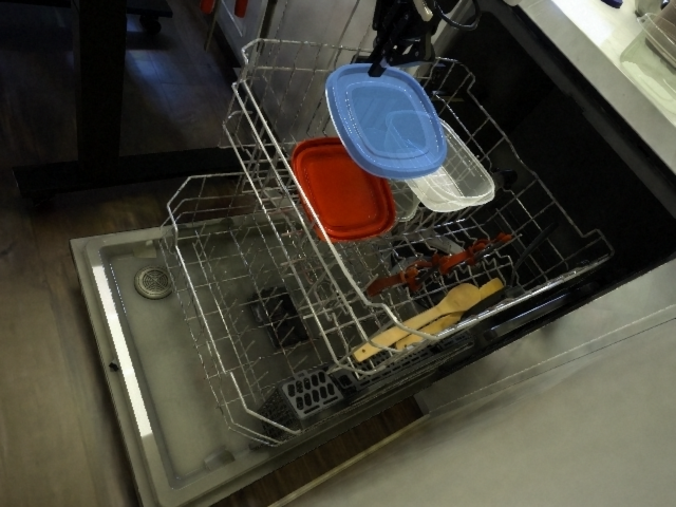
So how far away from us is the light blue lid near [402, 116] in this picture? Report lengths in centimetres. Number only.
59.7
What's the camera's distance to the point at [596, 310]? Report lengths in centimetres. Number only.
73.1
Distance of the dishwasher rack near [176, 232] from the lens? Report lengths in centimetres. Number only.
76.0
